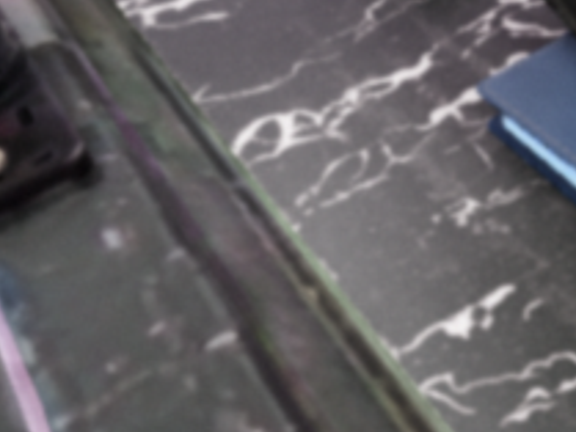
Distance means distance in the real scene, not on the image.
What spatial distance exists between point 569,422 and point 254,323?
0.389ft

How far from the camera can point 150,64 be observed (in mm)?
526

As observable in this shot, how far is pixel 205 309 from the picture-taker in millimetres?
382

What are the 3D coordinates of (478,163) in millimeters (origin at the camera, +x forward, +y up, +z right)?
(392, 19, 69)

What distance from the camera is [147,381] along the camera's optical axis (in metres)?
0.365

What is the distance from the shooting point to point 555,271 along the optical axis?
1.125 ft

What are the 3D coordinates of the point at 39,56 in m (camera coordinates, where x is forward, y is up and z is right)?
(0.542, 0.076, -0.115)

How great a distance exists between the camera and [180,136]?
47.1 centimetres

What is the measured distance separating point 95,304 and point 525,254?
0.153 m

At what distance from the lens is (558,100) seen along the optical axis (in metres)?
0.374

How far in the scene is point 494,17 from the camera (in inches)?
17.98

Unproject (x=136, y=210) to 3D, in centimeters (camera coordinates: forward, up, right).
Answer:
(43.3, 0.2, -5.7)

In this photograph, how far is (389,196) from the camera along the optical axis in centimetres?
39.2

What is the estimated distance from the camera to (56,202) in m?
0.451

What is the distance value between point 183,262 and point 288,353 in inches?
2.45
